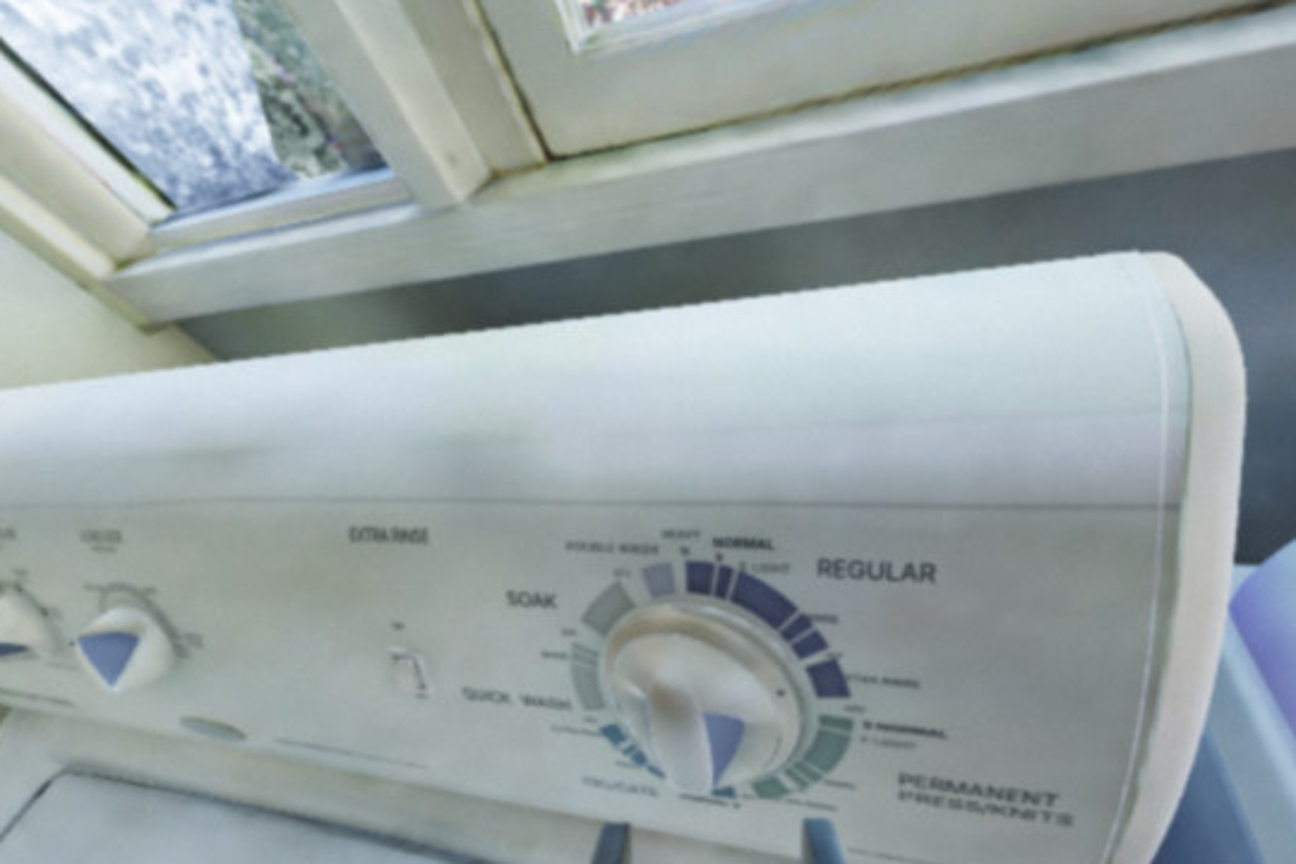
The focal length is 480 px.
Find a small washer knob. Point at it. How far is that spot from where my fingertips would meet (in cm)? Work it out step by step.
Where the fingertips would meet: at (715, 852), depth ≈ 11.5 cm
Small washer knob: at (123, 670), depth ≈ 21.8 cm
Ahead = object depth − fingertip depth = 21.8 − 11.5 = 10.3 cm
Right of the fingertips ≈ -27.1 cm
Down from the fingertips ≈ 0.3 cm
Straight-line distance = √(ahead² + right² + down²) = √(10.3² + (-27.1)² + 0.3²) = 29.0 cm
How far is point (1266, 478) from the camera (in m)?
0.417
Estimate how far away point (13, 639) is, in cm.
24.3
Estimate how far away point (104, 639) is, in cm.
22.1
